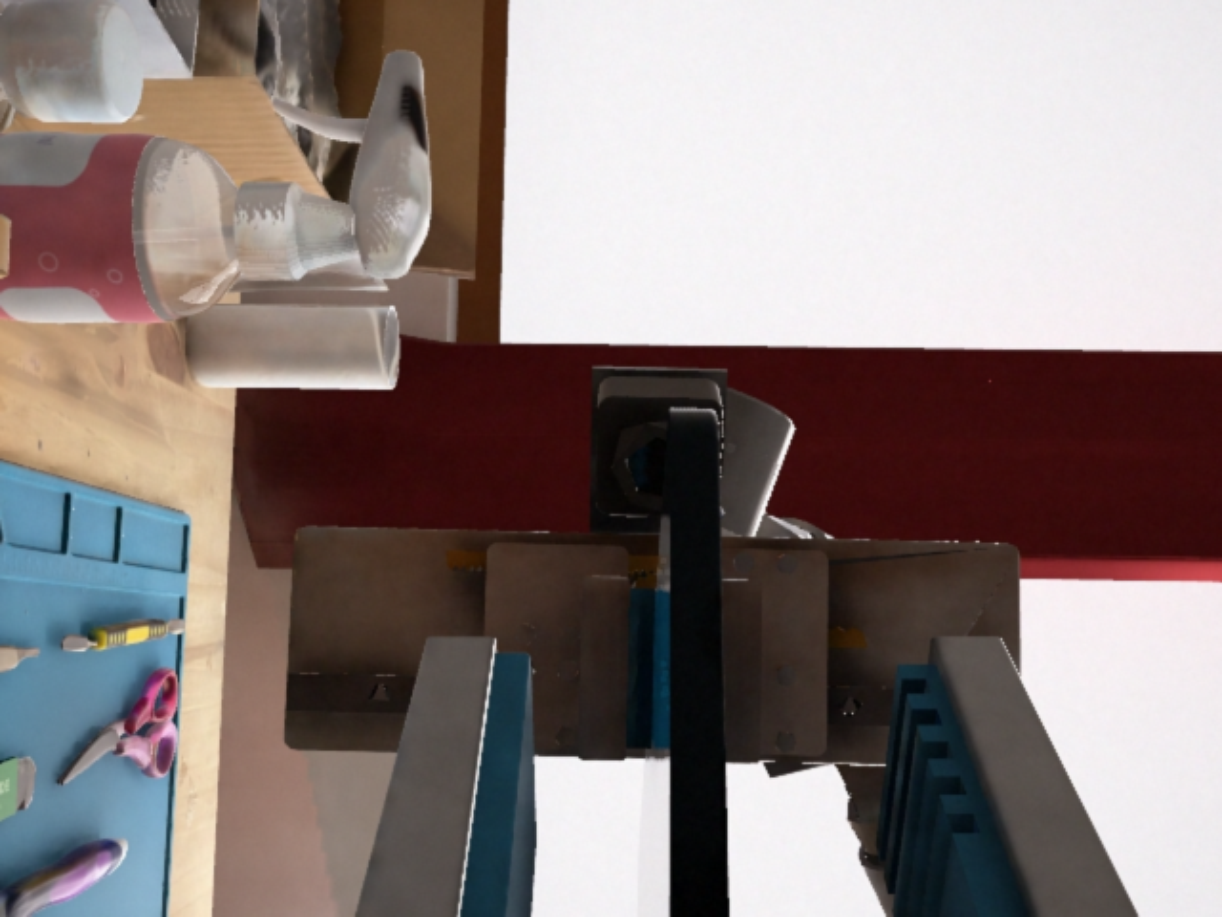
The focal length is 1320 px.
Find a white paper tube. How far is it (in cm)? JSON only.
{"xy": [285, 342], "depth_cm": 71.3}
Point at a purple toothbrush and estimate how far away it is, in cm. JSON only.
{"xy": [33, 898], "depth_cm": 50.6}
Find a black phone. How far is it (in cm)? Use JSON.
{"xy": [690, 507], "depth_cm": 12.4}
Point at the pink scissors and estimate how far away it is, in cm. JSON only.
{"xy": [144, 761], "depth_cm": 63.7}
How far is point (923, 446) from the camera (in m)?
1.249
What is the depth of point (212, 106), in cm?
50.0
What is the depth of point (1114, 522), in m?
1.264
